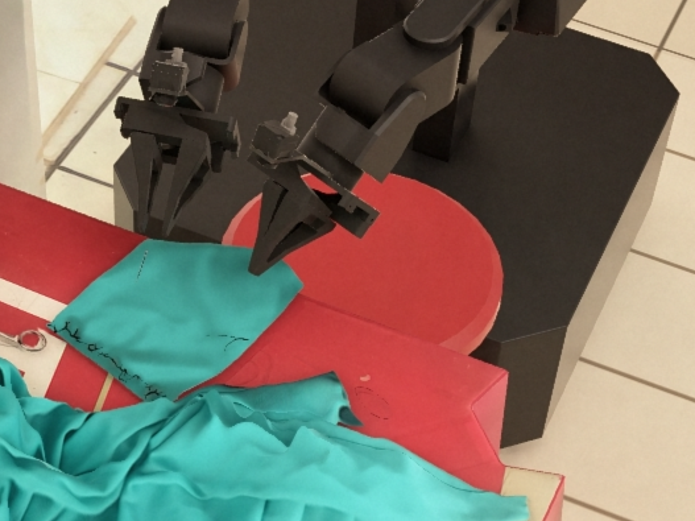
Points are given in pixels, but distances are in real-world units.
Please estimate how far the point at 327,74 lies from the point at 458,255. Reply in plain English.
approx 52cm
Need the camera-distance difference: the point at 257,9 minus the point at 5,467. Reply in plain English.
124cm, approximately.
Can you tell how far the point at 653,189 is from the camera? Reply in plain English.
The camera is 264cm from the point at 653,189.
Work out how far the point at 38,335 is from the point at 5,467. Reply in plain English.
It comes to 20cm.
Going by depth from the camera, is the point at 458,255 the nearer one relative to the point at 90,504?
no
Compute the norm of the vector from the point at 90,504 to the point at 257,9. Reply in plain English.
Close to 133cm.
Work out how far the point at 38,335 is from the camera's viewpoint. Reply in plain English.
Depth: 154cm.
